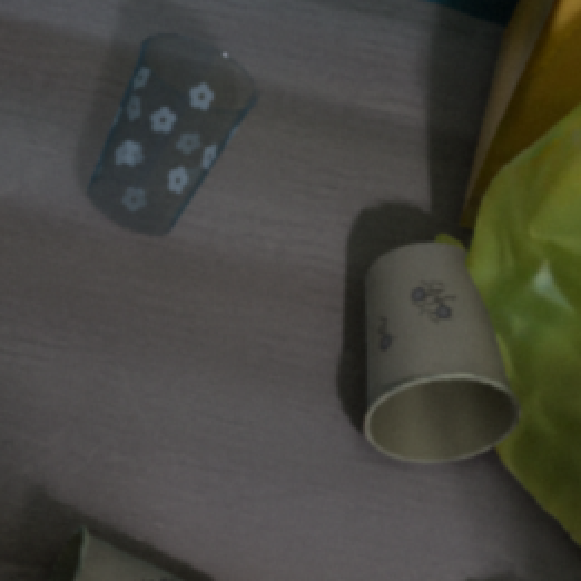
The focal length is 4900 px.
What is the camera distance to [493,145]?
7.534ft

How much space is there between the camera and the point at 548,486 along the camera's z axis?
2269 millimetres

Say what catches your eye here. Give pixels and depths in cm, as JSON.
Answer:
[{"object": "clear plastic cup", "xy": [161, 96], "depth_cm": 228.6}]

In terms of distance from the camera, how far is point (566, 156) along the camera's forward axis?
2.188 metres

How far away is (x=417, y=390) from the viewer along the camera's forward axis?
229.9 cm

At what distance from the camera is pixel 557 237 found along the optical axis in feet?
7.272

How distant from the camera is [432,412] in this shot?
2294 mm

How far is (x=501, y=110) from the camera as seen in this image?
233.3 cm
